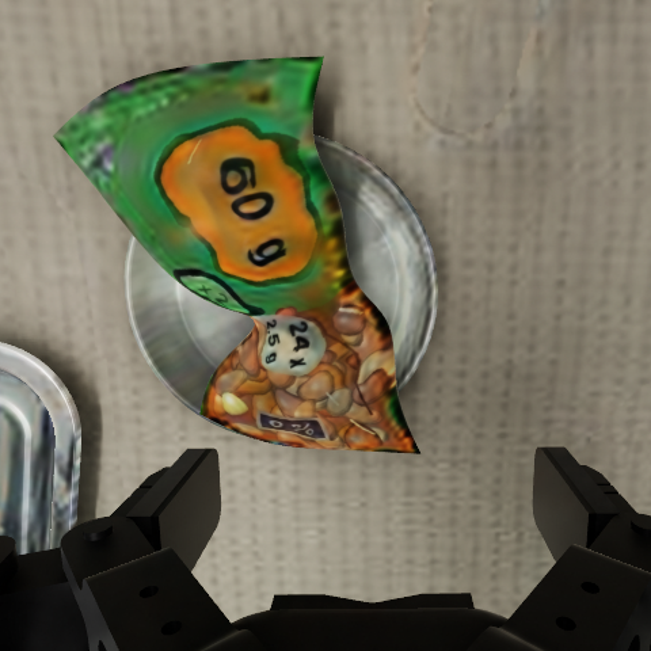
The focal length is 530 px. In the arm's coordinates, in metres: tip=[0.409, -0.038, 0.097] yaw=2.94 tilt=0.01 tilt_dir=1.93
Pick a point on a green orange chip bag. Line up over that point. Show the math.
Green orange chip bag: pixel (248, 151)
Where the gripper would land: (379, 386)
Offset right in the picture: about -0.049 m
Offset up in the picture: about 0.096 m
Picture right, in the arm's axes = (cos(yaw), sin(yaw)) = (cos(2.94), sin(2.94)) = (-0.980, 0.200)
Picture up, in the arm's axes = (-sin(yaw), cos(yaw)) = (-0.200, -0.980)
Move = offset right * picture right + offset up * picture up = -0.049 * (-0.980, 0.200) + 0.096 * (-0.200, -0.980) = (0.029, -0.104) m
Goal = tip + move = (0.409, -0.038) + (0.029, -0.104) = (0.438, -0.142) m
Length of the move = sqrt(0.029^2 + (-0.104)^2) = 0.108 m
Lined up already (within 0.02 m)? 0.108 >= 0.02, so no
